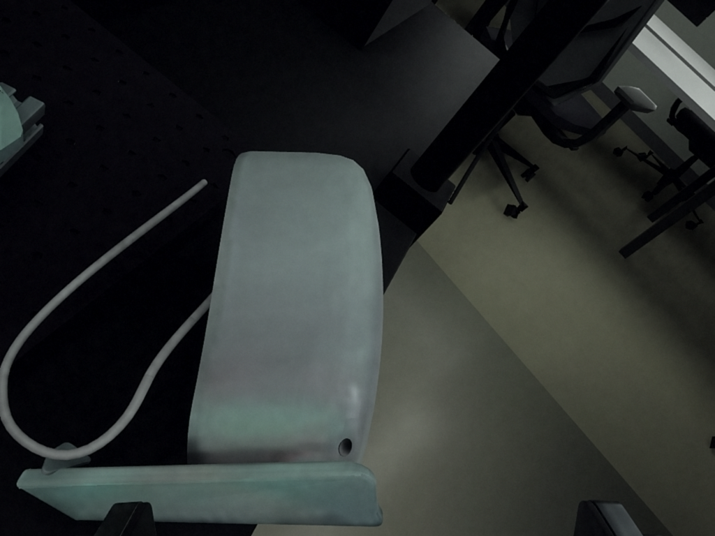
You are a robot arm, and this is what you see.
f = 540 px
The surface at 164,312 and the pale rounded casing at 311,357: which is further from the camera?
the surface at 164,312
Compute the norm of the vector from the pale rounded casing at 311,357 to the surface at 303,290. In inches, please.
1.3in
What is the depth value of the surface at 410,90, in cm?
69.1cm
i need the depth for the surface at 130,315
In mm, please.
302mm
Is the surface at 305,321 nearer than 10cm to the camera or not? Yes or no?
no
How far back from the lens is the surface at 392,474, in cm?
124.4cm
